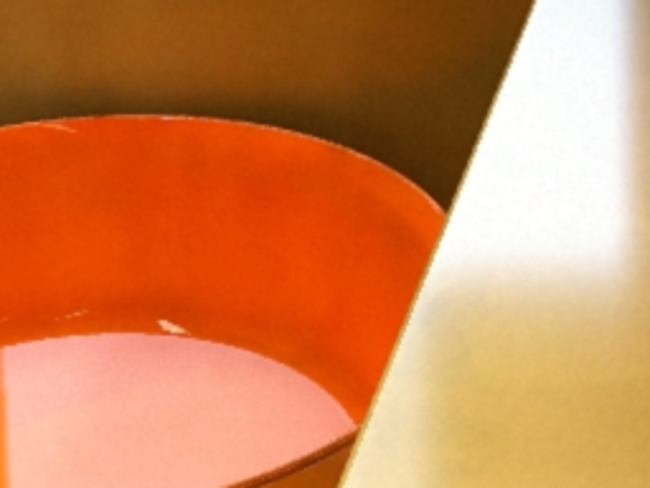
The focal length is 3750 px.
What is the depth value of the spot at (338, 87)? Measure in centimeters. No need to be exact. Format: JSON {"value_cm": 79}
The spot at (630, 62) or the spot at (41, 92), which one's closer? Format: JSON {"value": "spot at (630, 62)"}
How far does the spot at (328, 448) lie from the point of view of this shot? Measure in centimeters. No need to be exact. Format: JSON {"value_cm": 67}
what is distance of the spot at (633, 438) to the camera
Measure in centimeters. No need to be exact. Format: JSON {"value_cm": 33}
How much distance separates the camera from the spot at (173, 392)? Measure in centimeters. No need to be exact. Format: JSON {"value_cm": 78}
